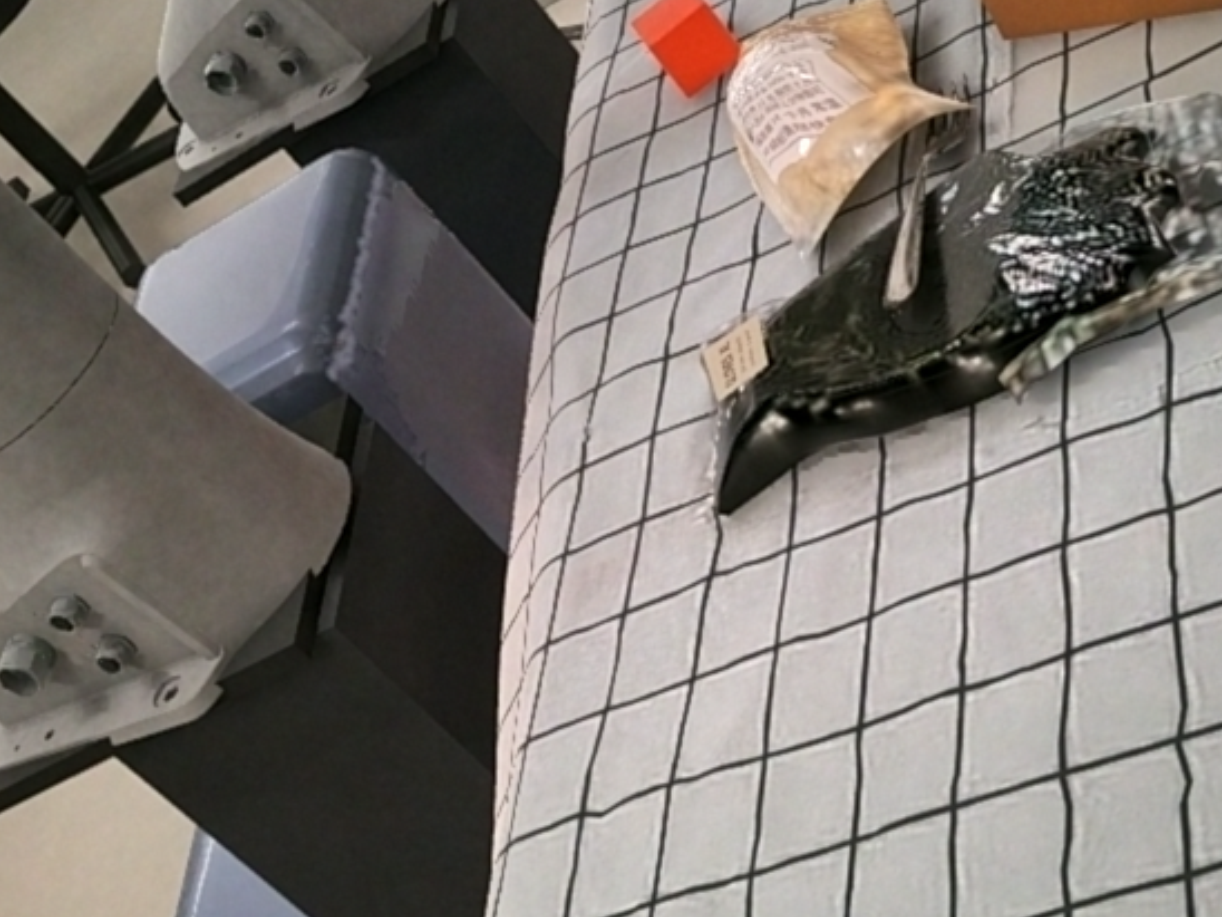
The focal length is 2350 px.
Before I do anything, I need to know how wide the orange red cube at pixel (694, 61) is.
4.9 cm
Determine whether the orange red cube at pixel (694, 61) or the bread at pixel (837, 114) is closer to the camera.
The bread is the nearer one.
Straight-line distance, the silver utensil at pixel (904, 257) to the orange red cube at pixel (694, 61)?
That's roughly 29.8 cm.
